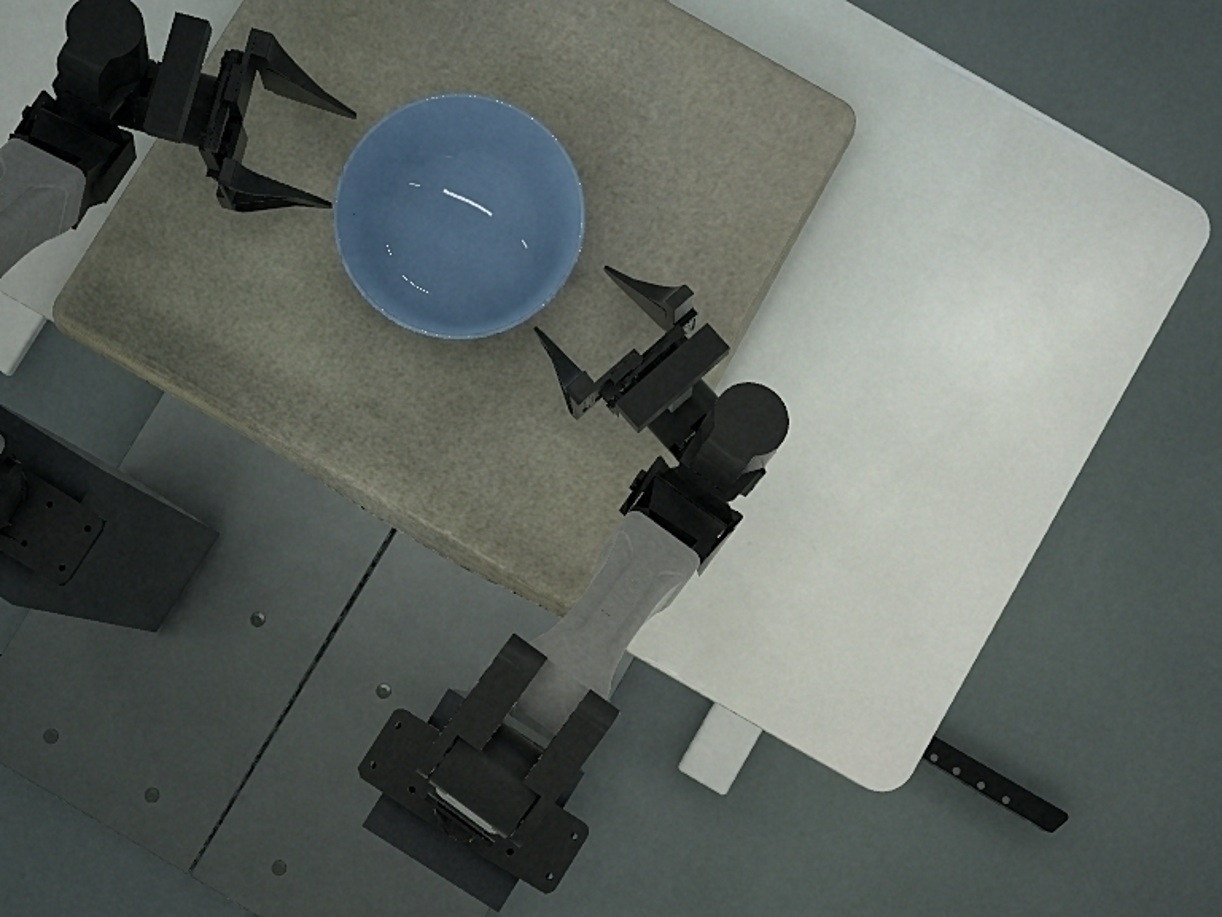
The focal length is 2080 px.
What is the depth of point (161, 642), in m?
2.483
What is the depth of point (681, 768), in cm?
246.6
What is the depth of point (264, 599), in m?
2.493
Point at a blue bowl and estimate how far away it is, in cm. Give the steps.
Location: (416, 215)
Edge pixels: (370, 127), (547, 304)
Size in pixels = √((547 − 370)² + (304 − 127)²) = 250 px
True size ≈ 20.0 cm
Depth = focal length × true size ÷ size in pixels = 2080 × 20.0 ÷ 250 = 166.4 cm
